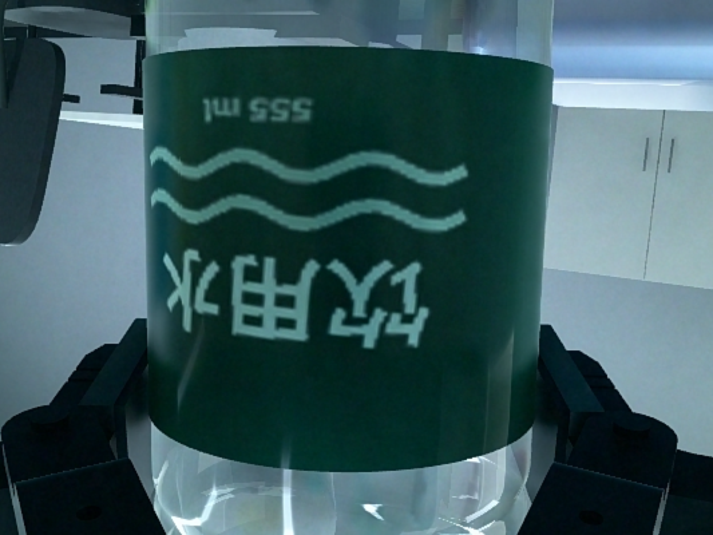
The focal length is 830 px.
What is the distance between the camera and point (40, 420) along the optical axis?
0.356 ft

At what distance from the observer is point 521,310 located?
0.397 feet

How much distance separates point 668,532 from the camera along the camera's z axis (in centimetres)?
10.8

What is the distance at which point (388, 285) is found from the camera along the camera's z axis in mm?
108

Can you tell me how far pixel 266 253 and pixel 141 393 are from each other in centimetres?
3.6

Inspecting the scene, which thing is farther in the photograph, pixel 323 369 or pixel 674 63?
pixel 674 63

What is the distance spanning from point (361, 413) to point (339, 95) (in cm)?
4.1

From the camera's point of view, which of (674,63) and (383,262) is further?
(674,63)

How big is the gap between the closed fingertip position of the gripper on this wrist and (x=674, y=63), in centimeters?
40.0

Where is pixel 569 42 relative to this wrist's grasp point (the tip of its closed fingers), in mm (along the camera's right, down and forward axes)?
(131, -156, 348)

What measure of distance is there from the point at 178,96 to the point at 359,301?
3.7 cm

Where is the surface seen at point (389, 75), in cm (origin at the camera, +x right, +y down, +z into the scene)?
(0.4, -2.4, 10.4)

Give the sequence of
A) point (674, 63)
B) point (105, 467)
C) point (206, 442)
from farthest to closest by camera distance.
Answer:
1. point (674, 63)
2. point (206, 442)
3. point (105, 467)

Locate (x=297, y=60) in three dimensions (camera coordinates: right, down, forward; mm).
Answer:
(-7, -26, 104)

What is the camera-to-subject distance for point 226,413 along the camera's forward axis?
114 mm

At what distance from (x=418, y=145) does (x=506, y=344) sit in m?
0.032

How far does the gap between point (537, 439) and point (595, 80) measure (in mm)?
431

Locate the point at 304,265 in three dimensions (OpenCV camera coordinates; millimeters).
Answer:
(-7, 0, 107)

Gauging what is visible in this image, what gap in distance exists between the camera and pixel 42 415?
11.0cm

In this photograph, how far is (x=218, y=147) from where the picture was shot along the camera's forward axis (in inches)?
4.31

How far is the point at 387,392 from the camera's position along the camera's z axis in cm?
11.0

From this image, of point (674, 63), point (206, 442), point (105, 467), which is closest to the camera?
point (105, 467)

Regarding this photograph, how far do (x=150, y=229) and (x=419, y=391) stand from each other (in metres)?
0.047

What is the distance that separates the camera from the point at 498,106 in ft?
0.365

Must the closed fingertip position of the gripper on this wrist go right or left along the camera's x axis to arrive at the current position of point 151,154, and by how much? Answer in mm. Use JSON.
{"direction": "left", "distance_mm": 27}

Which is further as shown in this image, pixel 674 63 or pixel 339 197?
pixel 674 63

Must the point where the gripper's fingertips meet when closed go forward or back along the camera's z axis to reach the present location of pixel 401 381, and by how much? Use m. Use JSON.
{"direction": "back", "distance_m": 0.045}
